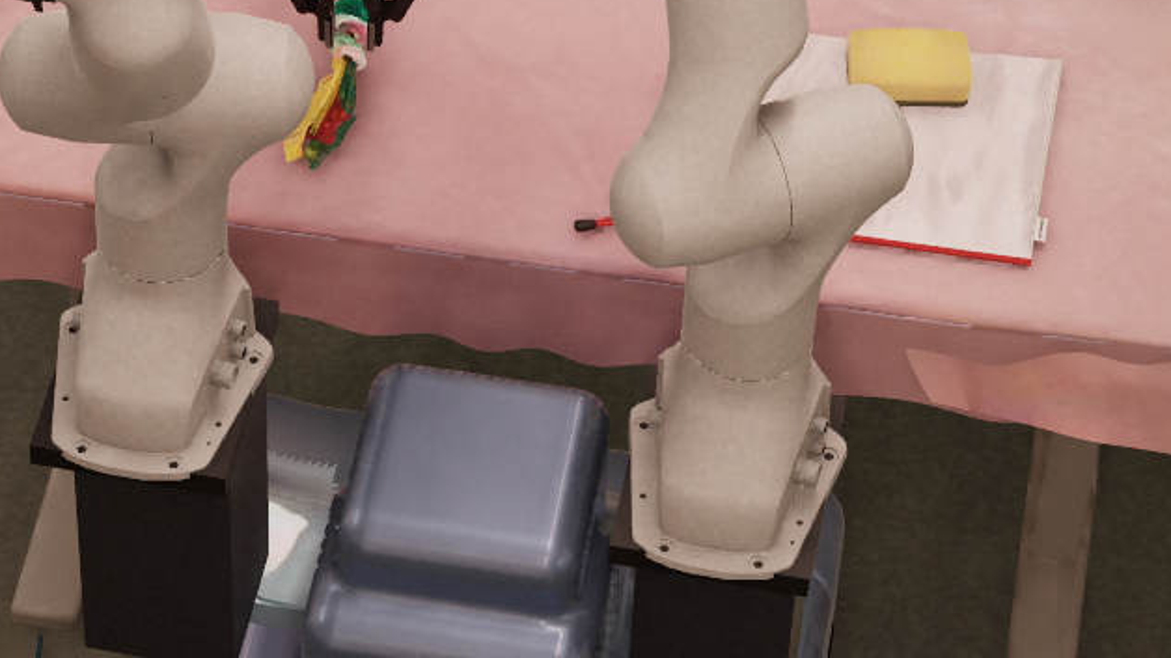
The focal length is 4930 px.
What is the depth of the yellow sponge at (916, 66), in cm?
449.6
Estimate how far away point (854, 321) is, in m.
4.363
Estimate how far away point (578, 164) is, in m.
4.447
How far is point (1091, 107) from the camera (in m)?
4.515
